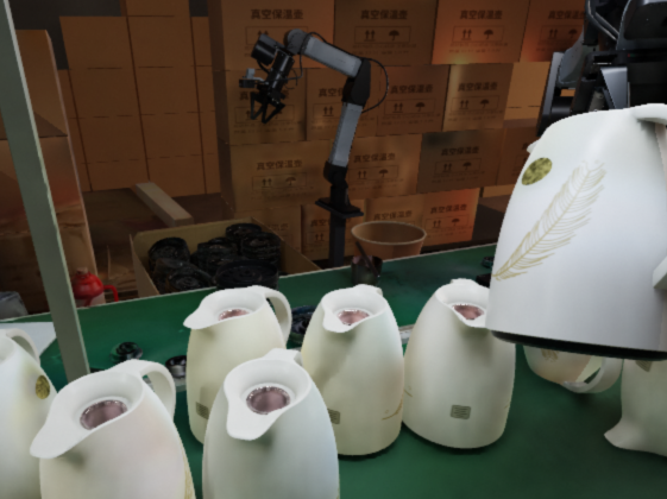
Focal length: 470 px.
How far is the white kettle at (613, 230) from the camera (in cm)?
37.1
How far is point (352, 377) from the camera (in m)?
0.578
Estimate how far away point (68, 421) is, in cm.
42.8
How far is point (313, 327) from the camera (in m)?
0.608
